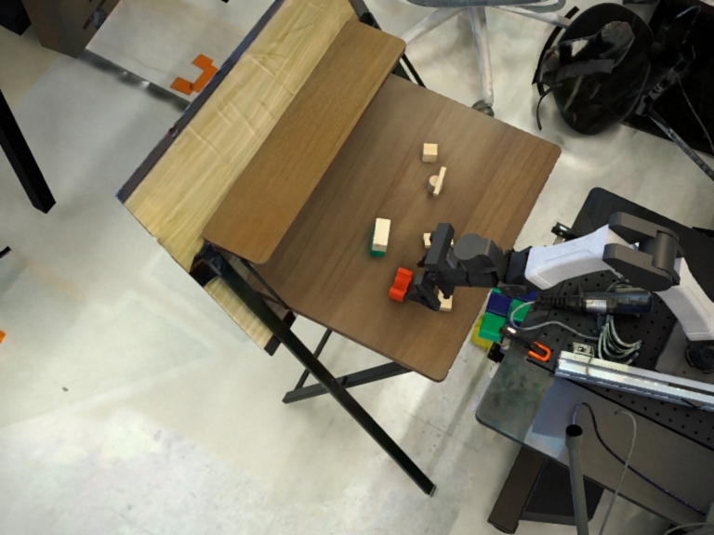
How much distance separates the camera from the red arch block at column 397, row 292, in m? Roughly is fine. -> Roughly 2.0 metres.
So how far away from us is the spot at column 59, row 488 in this picture, in m? Roughly is fine. -> Roughly 2.5 metres.
What is the direct line distance between the spot at column 406, row 211 and the spot at column 59, row 488, in m? Roughly is fine. -> Roughly 1.2 metres.
The spot at column 432, row 494 and the red arch block at column 397, row 292: distance, in m? Roughly is fine. -> Roughly 0.8 metres.
How far is the spot at column 196, row 9 from me, looking through this camera, in m? Roughly is fine. -> Roughly 3.2 metres.
For this image, is the camera closer to the spot at column 516, row 102 or not, when compared with the spot at column 333, row 531? -> No.
